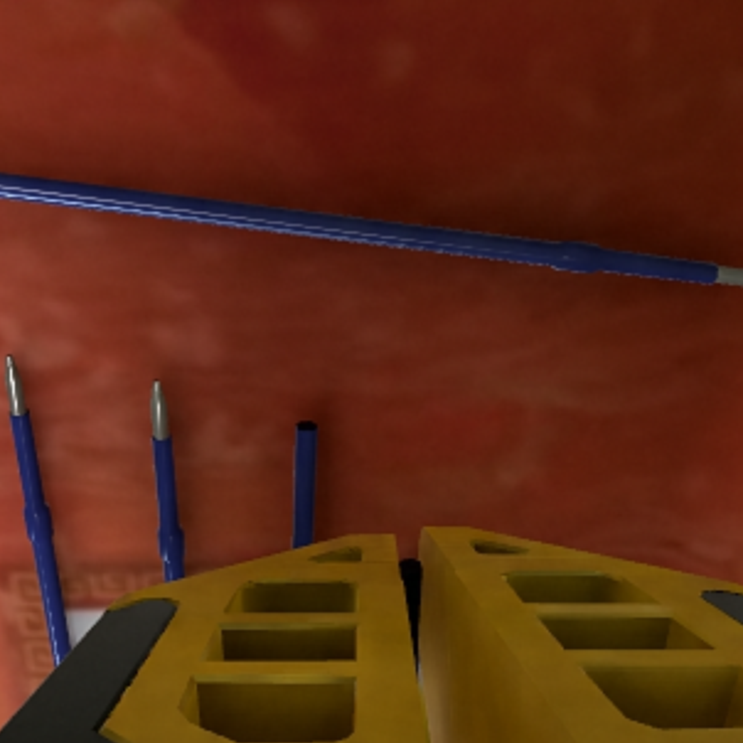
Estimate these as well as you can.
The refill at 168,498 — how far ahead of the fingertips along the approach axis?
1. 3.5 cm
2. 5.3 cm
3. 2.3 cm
3

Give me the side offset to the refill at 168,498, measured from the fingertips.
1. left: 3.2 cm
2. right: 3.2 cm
1

